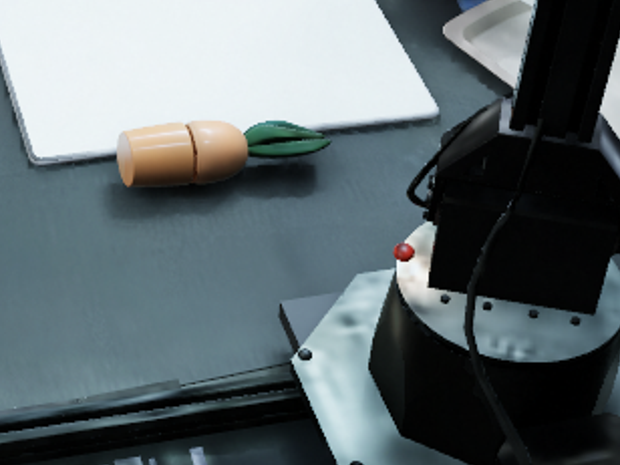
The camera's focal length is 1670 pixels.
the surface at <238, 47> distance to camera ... 118.3 cm
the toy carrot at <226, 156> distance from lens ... 105.6 cm
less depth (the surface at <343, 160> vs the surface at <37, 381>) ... The surface at <37, 381>
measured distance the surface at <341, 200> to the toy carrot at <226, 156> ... 8.0 cm
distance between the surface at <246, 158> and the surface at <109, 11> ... 19.8 cm
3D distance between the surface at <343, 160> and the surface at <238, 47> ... 13.1 cm
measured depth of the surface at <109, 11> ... 120.1 cm
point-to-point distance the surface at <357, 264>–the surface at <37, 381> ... 21.4 cm
